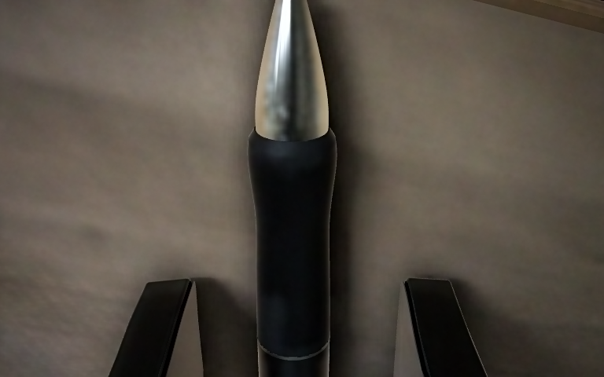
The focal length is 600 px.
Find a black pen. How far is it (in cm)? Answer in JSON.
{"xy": [298, 209], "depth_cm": 7.6}
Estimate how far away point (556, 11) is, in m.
0.077
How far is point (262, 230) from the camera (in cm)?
8.0
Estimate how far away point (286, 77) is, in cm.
7.1
